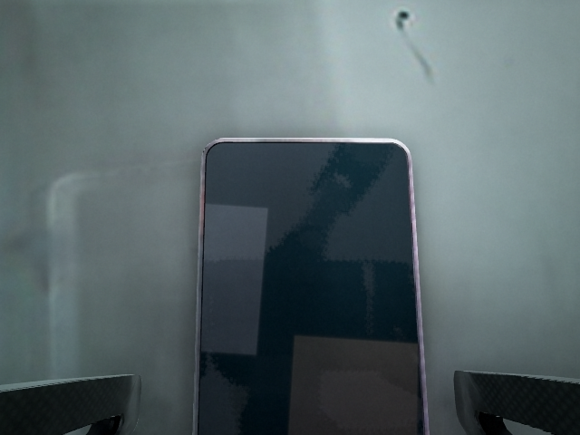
[INFO] fingertip distance (the spot at pixel (15,226)): 120 mm
[INFO] required vertical end effector shift to the spot at pixel (545,350), wrist frame: 9 mm up
[INFO] TCP approach offset of the spot at pixel (545,350): 15 mm
[INFO] distance from fingertips to the spot at pixel (33,97): 149 mm
[INFO] the spot at pixel (545,350) L/R of the fingertips: right
